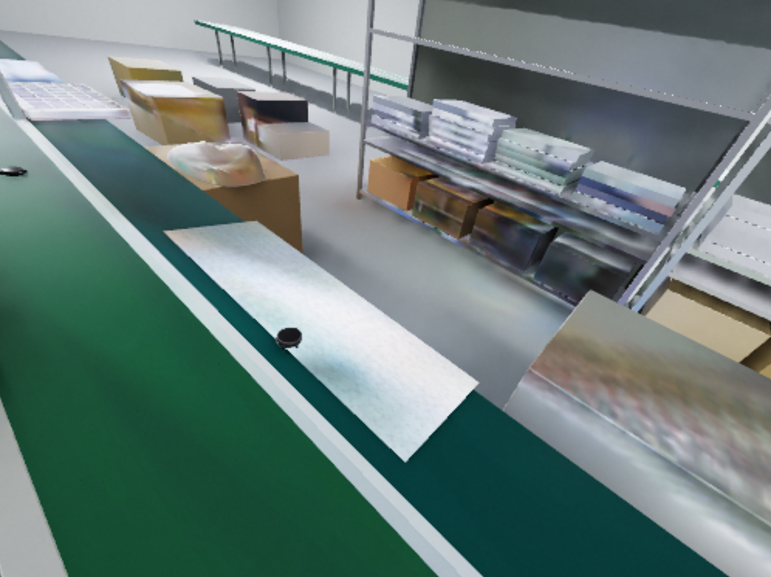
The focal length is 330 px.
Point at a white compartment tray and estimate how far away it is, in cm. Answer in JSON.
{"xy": [59, 98], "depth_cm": 134.4}
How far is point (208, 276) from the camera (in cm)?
71.2
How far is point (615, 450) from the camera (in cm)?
61.9
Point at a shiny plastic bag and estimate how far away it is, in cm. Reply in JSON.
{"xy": [231, 160], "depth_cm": 144.4}
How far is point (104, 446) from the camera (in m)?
0.429
